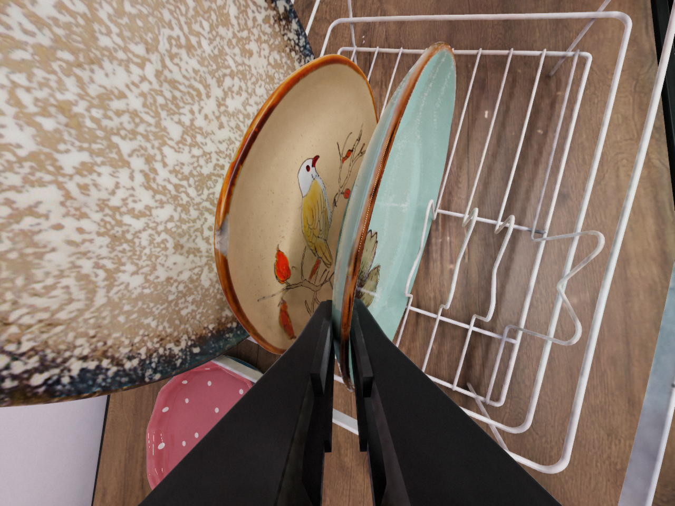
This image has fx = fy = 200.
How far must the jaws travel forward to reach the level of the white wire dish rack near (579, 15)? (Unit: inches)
8.0 inches
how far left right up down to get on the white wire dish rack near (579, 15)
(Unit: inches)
right: 8.6 inches, up: 6.5 inches
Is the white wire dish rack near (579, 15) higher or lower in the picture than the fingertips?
higher
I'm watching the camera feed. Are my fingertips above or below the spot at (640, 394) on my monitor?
above
